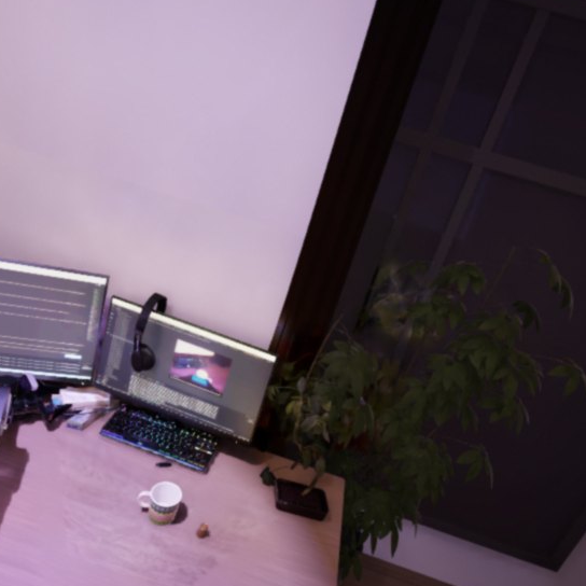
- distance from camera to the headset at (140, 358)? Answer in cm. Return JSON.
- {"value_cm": 140}
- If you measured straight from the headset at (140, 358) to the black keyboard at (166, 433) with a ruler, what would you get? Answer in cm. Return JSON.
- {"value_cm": 28}
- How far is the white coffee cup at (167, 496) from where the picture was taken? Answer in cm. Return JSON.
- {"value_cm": 129}
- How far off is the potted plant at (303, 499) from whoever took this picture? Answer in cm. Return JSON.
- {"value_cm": 142}
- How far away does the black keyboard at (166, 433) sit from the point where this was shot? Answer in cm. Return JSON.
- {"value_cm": 150}
